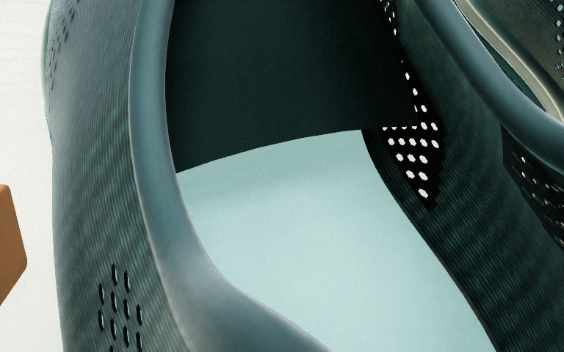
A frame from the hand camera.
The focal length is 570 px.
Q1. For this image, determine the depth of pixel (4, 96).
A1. Somewhere near 19.2 centimeters.

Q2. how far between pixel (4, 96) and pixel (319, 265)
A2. Looks like 13.7 centimeters.

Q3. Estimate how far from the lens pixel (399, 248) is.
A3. It's roughly 11.5 centimeters from the lens.

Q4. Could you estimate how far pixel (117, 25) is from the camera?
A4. Estimated at 8.2 centimeters.

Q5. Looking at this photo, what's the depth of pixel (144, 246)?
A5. I'd estimate 6.2 centimeters.

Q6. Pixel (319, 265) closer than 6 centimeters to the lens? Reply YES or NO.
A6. NO

